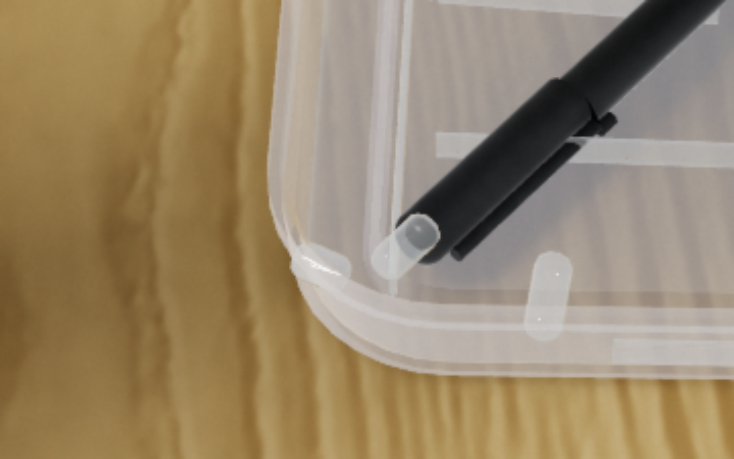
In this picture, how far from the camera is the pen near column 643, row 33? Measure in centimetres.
54.8 centimeters
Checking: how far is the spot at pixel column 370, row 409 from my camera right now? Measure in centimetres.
52.3 centimeters
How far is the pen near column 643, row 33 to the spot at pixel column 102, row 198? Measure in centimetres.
9.7 centimeters
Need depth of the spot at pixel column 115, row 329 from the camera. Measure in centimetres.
53.5 centimeters
